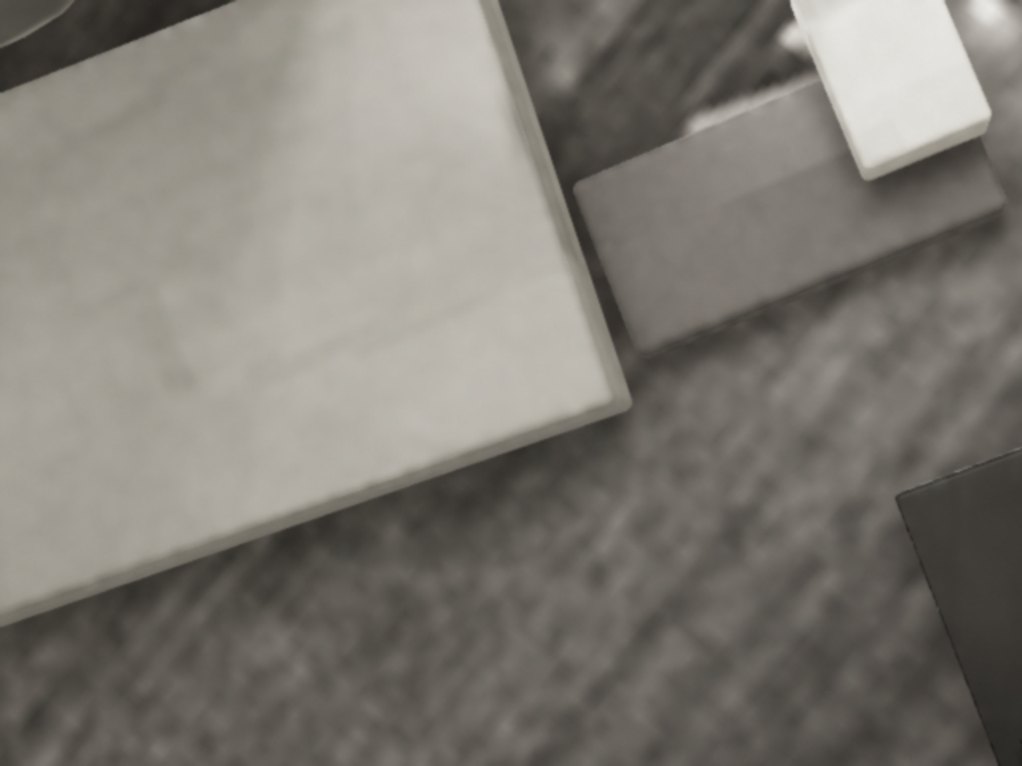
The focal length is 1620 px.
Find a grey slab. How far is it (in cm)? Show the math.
Pixel: (861, 206)
Edge pixels: (589, 233), (975, 76)
Span in pixels = sqrt((975 - 589)**2 + (233 - 76)**2) = 417 px
Physical span ~ 15.8 cm
Depth = focal length * physical span / span in pixels = 1620 * 15.8 / 417 = 61.4 cm
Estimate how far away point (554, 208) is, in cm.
62.3
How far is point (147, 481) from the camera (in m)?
0.63
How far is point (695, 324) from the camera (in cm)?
63.1
